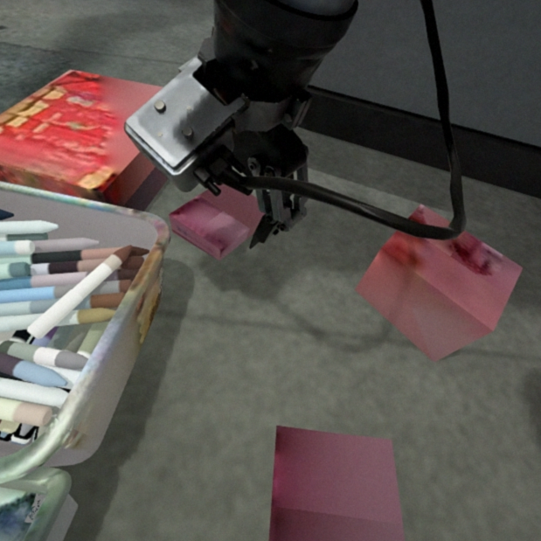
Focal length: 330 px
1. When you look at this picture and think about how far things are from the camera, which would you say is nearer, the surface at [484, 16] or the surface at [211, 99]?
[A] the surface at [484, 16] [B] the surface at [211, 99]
[B] the surface at [211, 99]
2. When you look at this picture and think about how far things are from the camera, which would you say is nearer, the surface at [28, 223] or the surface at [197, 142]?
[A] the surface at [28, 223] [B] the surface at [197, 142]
[B] the surface at [197, 142]
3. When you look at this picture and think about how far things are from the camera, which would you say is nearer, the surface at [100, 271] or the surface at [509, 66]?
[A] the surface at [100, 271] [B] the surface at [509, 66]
[A] the surface at [100, 271]
